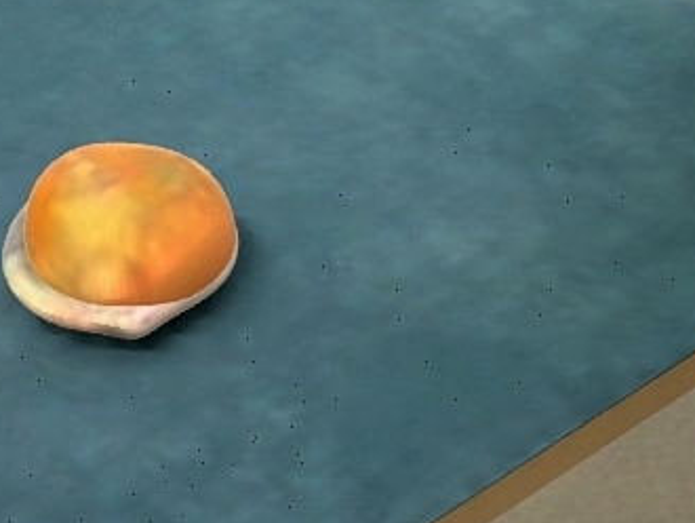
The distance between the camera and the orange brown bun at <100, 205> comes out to 73.3cm.
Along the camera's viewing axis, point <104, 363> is 74.0cm out.
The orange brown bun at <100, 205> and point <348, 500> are 14.8cm apart.
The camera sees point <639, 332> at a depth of 73.4cm.
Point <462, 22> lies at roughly 87.4cm from the camera.
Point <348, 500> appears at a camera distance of 68.6cm.
